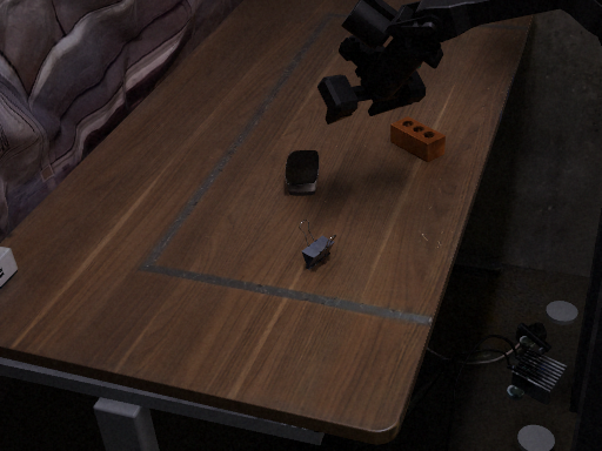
Tell me how far into the scene the black whiteboard eraser at 300,168 sits, measured from the camera.
A: 1.54 m B: 2.69 m
A: 1.54 m
is the orange brown block at 432,145 more distant from the lens than the binder clip at 315,254
A: No B: Yes
B: Yes
How far is the point at 145,395 from me, looking through this camera?
A: 1.19 m B: 4.57 m C: 2.33 m
A: 1.19 m
Find the distance between the binder clip at 315,254 and the orange brown block at 432,145.
A: 0.71 m B: 0.19 m C: 0.37 m D: 1.36 m
C: 0.37 m
How far off is the black whiteboard eraser at 300,168 from the point at 375,243?
A: 0.05 m B: 0.23 m C: 0.11 m
B: 0.23 m
Let me know the depth of the point at 79,430.
A: 5.11 m B: 7.70 m C: 3.40 m D: 2.26 m
D: 2.26 m
In this picture, how far from the camera is the point at 493,18?
A: 0.26 m B: 1.20 m C: 0.56 m D: 0.12 m
B: 1.20 m
How far does the camera sit from the point at 278,28?
A: 1.03 m B: 4.34 m C: 8.87 m D: 2.12 m
D: 2.12 m
